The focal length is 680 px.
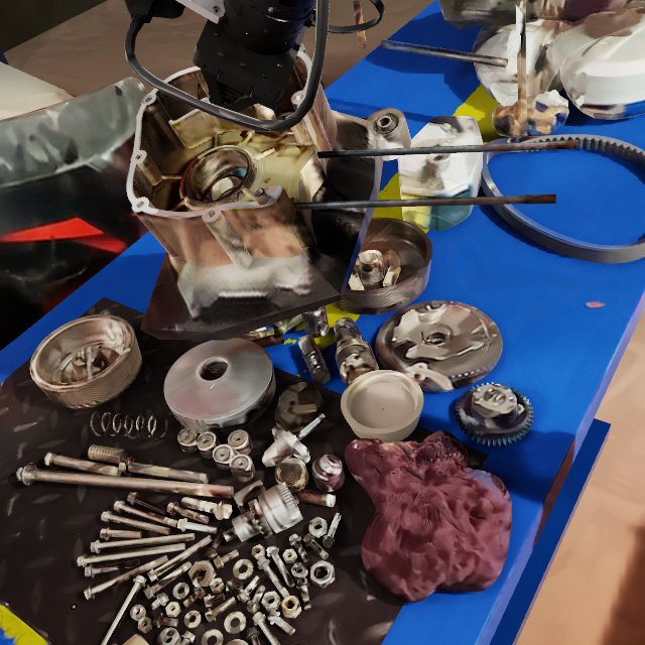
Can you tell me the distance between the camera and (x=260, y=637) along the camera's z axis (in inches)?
20.11

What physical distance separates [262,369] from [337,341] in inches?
3.29

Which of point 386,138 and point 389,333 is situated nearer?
point 386,138

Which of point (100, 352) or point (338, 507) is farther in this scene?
point (100, 352)

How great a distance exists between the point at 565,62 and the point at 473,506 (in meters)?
0.739

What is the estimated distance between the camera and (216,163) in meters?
0.578

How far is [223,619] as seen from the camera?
1.723ft

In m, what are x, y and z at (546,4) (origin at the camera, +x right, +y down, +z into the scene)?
(0.334, -0.474, 1.018)

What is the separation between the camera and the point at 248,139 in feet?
1.865

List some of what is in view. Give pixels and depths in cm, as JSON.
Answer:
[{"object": "medium bolt", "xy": [184, 567], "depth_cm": 55.5}, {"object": "maroon rag", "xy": [430, 541], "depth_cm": 50.6}, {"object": "silver pulley cone", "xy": [211, 370], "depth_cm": 69.0}, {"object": "small beige round cap", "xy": [387, 418], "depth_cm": 62.6}]

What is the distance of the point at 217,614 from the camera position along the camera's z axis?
1.714 ft

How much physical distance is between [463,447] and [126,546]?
0.296 metres

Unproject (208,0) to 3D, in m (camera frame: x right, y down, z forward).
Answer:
(-0.077, -0.216, 0.459)

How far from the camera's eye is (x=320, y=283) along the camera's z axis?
53.1cm

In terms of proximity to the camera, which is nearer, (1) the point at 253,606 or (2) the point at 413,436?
(1) the point at 253,606

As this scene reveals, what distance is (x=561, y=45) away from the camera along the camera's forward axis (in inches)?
38.89

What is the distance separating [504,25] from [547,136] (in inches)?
9.50

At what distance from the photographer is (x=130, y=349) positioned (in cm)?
71.3
